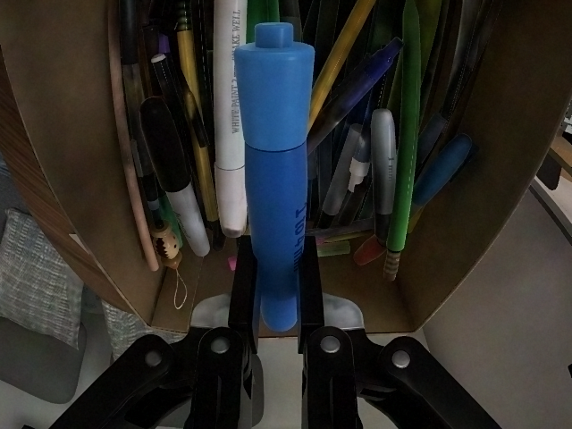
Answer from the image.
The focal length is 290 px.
the point at (221, 170) range from camera: 6 inches
est. distance the point at (527, 29) to the green pencil near (396, 245): 5 inches
camera range to the green pencil near (396, 245): 6 inches
farther from viewpoint the point at (66, 282) vs the point at (487, 37): The point at (66, 282)
distance between the point at (536, 70) and the point at (195, 203): 7 inches
front-most of the point at (195, 203), the point at (527, 29): The point at (527, 29)
